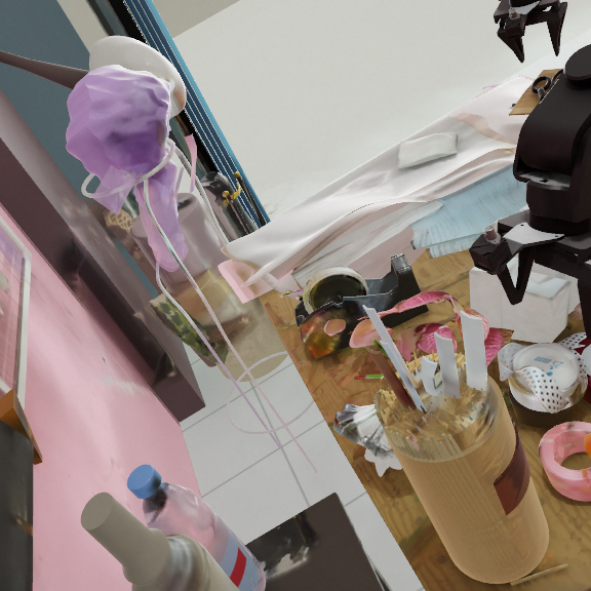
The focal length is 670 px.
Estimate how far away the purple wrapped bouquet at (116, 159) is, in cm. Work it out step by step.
Actual size ≈ 28.3 cm
Edges: (115, 214), (120, 65)
Size in pixels = √((120 - 115)² + (214 - 65)²) = 149 px
Depth = focal length · actual size / size in pixels = 670 · 28.3 / 149 = 127.3 cm
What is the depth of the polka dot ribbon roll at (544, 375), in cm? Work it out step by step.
Actual size ≈ 7.7 cm
Edges: (509, 381), (585, 370)
Size in pixels = √((585 - 509)² + (381 - 370)²) = 77 px
Depth = focal length · actual size / size in pixels = 670 · 7.7 / 77 = 67.0 cm
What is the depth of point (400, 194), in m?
1.094
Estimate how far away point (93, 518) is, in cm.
54.5
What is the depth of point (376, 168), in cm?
124.2
